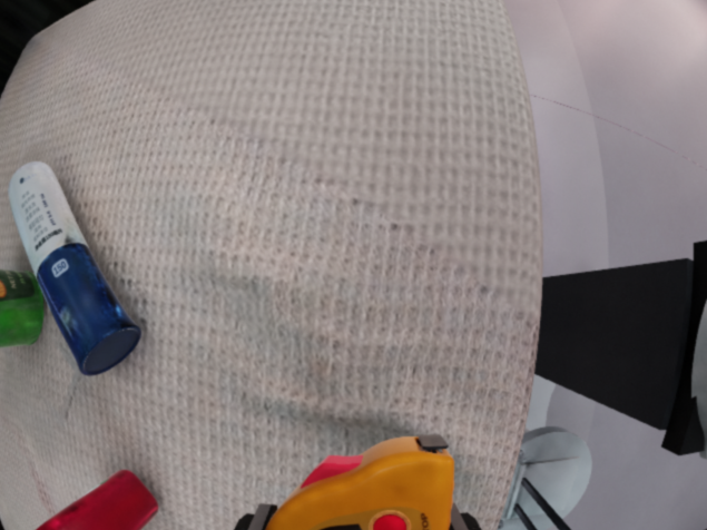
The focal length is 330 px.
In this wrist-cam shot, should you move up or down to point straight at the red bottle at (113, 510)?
down
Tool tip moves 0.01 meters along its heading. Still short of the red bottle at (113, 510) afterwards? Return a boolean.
True
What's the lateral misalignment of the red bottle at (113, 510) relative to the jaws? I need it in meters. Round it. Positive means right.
-0.15
